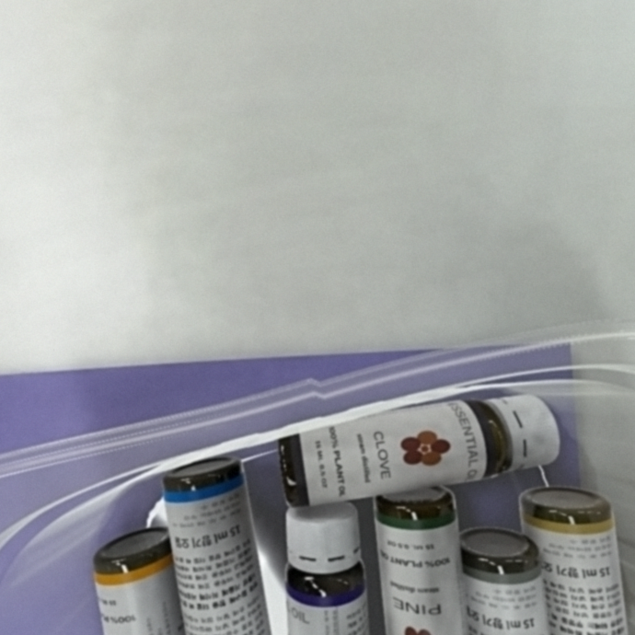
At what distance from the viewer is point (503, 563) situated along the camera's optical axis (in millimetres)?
102

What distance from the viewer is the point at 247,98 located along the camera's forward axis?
5.84 inches

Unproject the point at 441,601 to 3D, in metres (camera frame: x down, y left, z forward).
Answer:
(0.079, -0.033, 0.098)

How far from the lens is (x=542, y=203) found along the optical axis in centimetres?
15.0

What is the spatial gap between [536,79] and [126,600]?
213 millimetres

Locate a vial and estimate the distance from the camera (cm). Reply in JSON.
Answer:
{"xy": [224, 632], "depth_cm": 9.3}

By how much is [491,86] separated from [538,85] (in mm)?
17

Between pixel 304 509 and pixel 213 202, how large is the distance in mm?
106

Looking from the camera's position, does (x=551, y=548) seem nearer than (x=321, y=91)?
Yes

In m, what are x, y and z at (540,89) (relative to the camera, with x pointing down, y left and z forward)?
(-0.077, -0.078, 0.157)

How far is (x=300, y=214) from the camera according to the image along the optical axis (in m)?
0.143

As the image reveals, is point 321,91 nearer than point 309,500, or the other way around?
point 309,500

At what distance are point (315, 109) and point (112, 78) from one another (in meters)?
0.071

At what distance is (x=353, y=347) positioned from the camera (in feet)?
0.449

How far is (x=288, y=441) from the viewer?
106 millimetres

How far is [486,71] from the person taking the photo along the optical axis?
0.157m

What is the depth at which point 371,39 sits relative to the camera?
0.155 m
